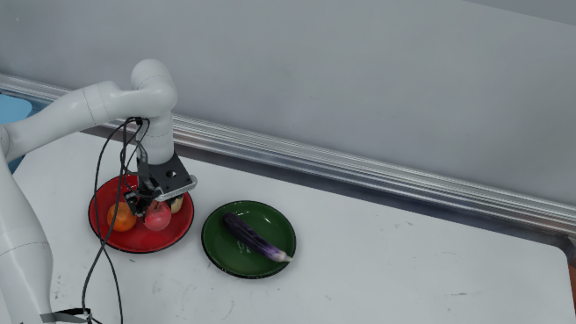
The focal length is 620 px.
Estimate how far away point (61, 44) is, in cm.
168.5
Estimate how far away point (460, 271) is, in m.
1.51
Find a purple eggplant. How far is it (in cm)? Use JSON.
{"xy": [267, 249], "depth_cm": 142.1}
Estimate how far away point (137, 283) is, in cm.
137.2
